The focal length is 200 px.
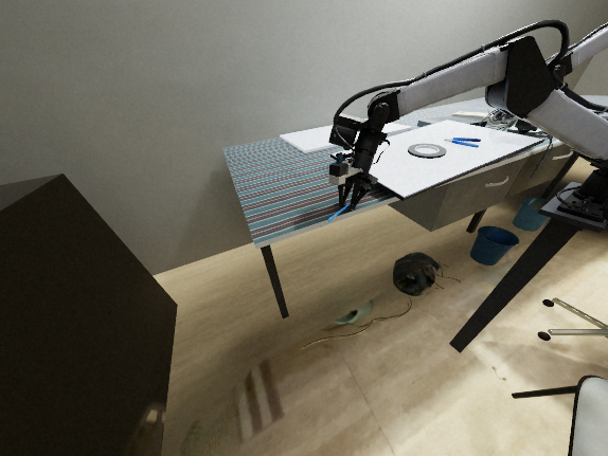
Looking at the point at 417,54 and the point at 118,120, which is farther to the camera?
the point at 417,54

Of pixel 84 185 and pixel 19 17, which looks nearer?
pixel 19 17

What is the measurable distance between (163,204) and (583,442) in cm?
190.8

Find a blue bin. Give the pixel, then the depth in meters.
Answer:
[484, 251], 1.273 meters

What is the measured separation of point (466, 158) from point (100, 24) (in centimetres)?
154.1

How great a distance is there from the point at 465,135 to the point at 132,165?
5.436 feet

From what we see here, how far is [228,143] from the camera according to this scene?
1.25 meters

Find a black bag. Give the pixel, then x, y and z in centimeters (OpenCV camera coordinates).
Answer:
(413, 280), at (64.8, 31.8, 116.3)

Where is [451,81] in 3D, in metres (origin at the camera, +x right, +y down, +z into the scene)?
(0.292, -0.288, 0.387)

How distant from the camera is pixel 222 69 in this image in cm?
105.3

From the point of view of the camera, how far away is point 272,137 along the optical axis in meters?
1.33

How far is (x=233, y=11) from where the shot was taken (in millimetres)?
955

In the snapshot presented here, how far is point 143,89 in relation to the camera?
97.9 centimetres

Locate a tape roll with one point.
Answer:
(412, 152)

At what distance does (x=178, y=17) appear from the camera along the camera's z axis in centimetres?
90.0

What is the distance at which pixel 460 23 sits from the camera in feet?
4.67

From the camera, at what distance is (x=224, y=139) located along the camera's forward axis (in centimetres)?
122.9

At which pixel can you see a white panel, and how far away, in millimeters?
(306, 140), 1150 millimeters

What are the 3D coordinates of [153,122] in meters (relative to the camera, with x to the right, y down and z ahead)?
(-0.812, -0.566, 1.058)

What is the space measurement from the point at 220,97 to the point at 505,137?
1.35 meters
